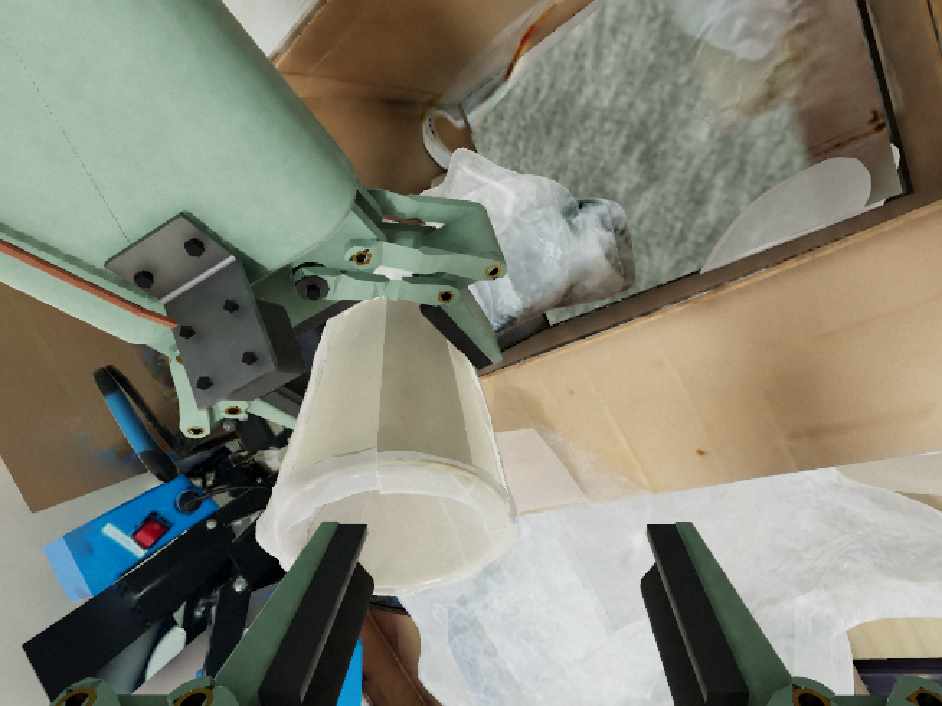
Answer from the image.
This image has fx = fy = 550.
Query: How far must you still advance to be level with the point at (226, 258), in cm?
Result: Approximately 2.2 centimetres.
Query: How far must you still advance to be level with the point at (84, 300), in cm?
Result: Approximately 2.1 centimetres.
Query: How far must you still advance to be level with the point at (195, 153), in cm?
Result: Approximately 1.0 centimetres.
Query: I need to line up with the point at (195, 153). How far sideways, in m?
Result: Best guess: 0.074 metres left.
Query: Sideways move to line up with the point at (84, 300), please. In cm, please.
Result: Should be 12.0 centimetres left.
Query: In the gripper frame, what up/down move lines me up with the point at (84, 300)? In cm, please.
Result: It's 6.2 centimetres up.
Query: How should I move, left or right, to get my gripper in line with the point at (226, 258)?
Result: From what I can see, left.
